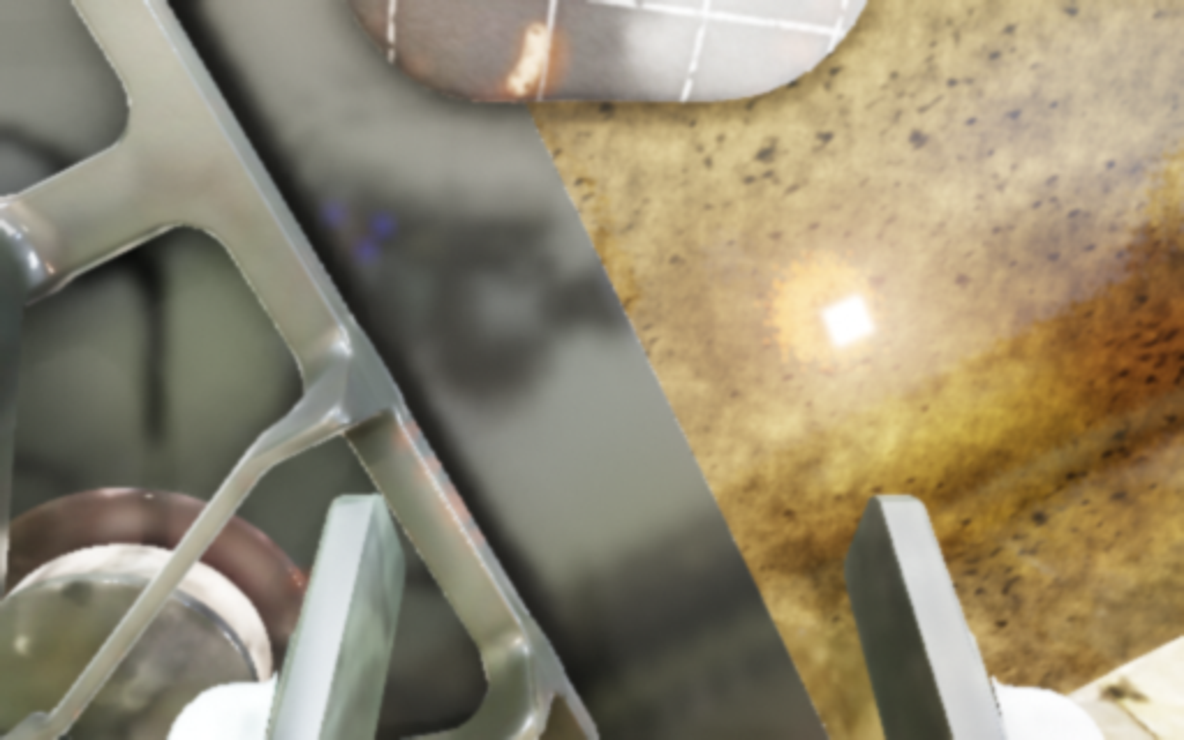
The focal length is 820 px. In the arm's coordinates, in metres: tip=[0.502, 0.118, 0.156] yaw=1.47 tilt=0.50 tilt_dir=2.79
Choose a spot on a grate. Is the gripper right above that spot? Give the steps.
Grate: pixel (183, 112)
Spot straight below the gripper: (554, 314)
Offset right in the picture: about -0.087 m
Offset up in the picture: about 0.057 m
Picture right, in the arm's axes = (cos(yaw), sin(yaw)) = (cos(1.47), sin(1.47)) = (0.101, 0.995)
Picture up, in the arm's axes = (-sin(yaw), cos(yaw)) = (-0.995, 0.101)
Move = offset right * picture right + offset up * picture up = -0.087 * (0.101, 0.995) + 0.057 * (-0.995, 0.101) = (-0.066, -0.081) m
Target = tip + move = (0.502, 0.118) + (-0.066, -0.081) = (0.436, 0.037) m
Length of the move = sqrt((-0.066)^2 + (-0.081)^2) = 0.104 m
Lined up (within 0.02 m)? 0.104 >= 0.02, so no
